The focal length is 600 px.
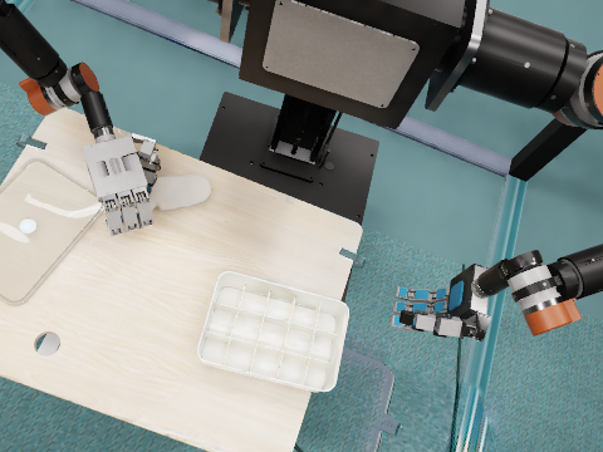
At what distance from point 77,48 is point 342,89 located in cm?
158.8

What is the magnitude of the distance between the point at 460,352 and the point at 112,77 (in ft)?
5.28

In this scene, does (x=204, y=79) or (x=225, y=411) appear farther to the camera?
(x=204, y=79)

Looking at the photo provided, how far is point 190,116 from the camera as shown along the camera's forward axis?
88.49 inches

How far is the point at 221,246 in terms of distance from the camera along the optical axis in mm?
1387

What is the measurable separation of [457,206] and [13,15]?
5.504 feet

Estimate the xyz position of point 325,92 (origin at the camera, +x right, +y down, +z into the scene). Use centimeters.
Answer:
(4.3, -23.6, 106.0)

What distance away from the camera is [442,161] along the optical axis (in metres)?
2.39

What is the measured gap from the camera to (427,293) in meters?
1.34

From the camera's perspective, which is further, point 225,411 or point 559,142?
point 559,142

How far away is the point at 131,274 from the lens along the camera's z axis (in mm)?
1323

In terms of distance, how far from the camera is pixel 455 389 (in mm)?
2028

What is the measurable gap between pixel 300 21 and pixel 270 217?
601 mm

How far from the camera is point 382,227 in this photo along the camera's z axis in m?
2.22

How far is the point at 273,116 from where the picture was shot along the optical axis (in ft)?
6.16

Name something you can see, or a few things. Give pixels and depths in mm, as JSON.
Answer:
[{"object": "beige rounded slab", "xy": [173, 200], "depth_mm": 1397}, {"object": "cream divided box", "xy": [239, 335], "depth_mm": 1311}, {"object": "clear box lid", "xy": [48, 211], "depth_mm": 1333}]

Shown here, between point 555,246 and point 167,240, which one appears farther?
point 555,246

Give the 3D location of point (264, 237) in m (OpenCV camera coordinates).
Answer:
(-0.087, 0.028, 1.415)
